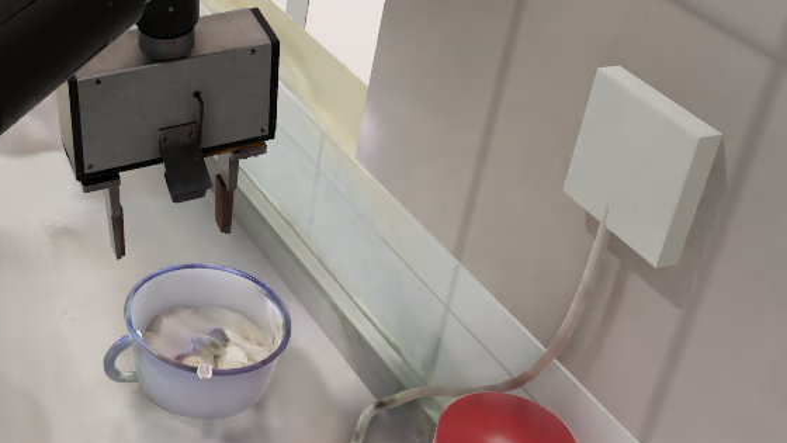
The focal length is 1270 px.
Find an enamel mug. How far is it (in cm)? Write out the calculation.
Pixel: (180, 312)
Opposite edges: (123, 304), (272, 372)
Size in the image = √((272 - 123)² + (372 - 304)²) = 164 px
Actual size ≈ 12.6 cm
Distance from the camera = focal length × actual size / size in the image = 1270 × 12.6 / 164 = 97.6 cm
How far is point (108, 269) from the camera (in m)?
1.133
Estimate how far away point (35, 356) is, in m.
1.016
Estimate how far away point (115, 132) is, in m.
0.824
